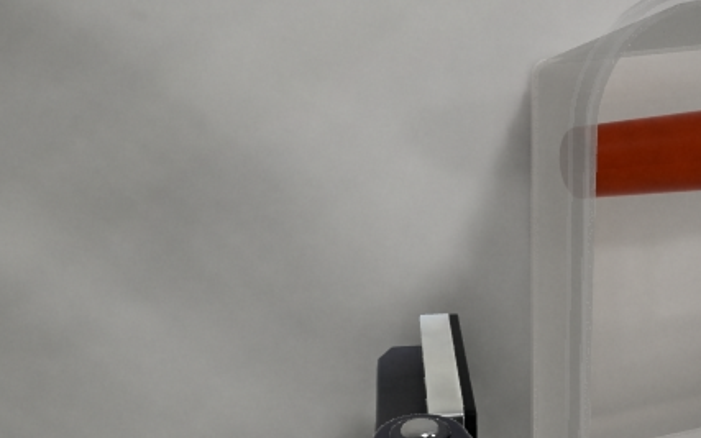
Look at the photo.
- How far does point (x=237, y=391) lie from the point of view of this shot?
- 18.9 centimeters
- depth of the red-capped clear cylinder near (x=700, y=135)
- 18.3 centimeters
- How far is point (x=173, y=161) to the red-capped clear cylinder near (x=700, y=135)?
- 9.7 centimeters
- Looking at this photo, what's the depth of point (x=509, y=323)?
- 20.2 centimeters
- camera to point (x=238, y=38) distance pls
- 17.2 centimeters
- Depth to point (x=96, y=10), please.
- 16.5 centimeters
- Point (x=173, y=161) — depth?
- 17.4 centimeters
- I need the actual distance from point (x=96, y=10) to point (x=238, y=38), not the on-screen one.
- 2.4 centimeters
